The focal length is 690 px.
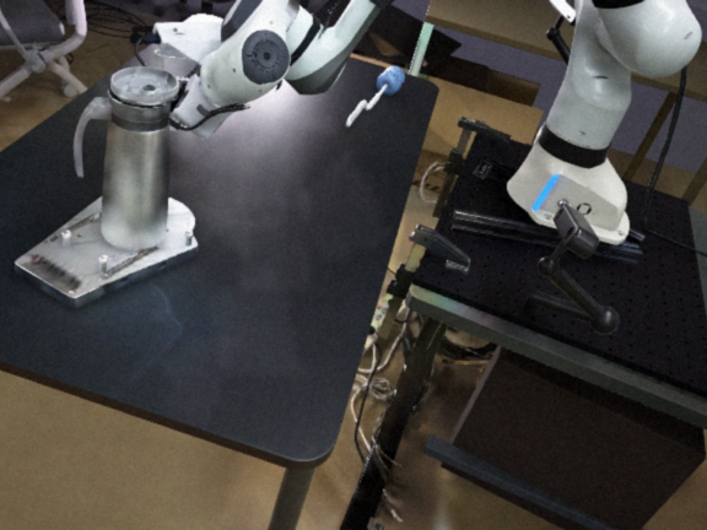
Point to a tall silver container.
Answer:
[140,141]

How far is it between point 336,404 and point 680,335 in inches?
22.96

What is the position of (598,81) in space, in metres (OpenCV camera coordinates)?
(0.384, -0.288, 1.099)

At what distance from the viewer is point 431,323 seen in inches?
46.63

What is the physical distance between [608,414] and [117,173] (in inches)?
44.26

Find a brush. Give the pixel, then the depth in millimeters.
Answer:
(395, 74), 1701 millimeters

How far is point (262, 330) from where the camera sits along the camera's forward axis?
974 millimetres

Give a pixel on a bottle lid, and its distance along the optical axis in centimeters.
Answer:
[162,88], 92.3 centimeters

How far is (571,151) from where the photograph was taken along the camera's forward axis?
1.145 meters

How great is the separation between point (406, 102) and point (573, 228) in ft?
3.099

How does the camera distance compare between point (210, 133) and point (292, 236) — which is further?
point (292, 236)

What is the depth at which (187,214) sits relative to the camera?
3.644 ft

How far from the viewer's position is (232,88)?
3.111ft

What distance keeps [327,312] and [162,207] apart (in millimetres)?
285

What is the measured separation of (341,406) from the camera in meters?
0.900

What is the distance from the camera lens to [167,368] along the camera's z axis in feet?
2.889

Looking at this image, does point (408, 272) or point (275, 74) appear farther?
point (408, 272)

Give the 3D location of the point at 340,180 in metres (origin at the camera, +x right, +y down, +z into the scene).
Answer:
(-0.025, -0.163, 1.343)

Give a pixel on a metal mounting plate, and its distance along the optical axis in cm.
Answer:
(79, 245), 99.1 cm

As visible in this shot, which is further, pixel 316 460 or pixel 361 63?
pixel 361 63

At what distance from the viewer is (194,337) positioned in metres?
0.933
